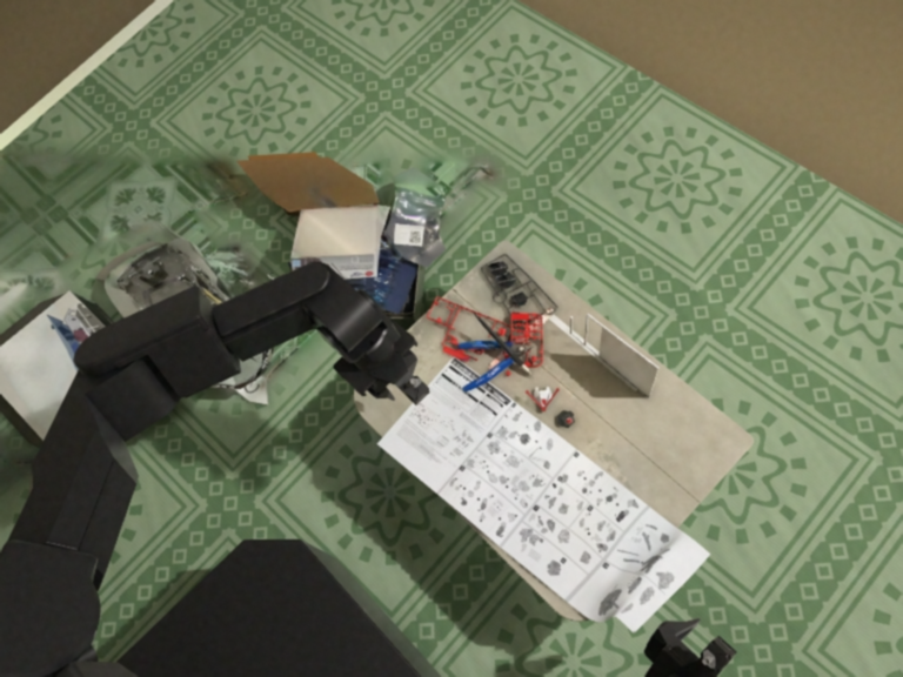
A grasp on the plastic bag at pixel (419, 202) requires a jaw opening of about 0.10 m.
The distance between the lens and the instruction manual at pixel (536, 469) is 1.20 m.
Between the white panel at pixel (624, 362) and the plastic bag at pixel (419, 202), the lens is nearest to the white panel.
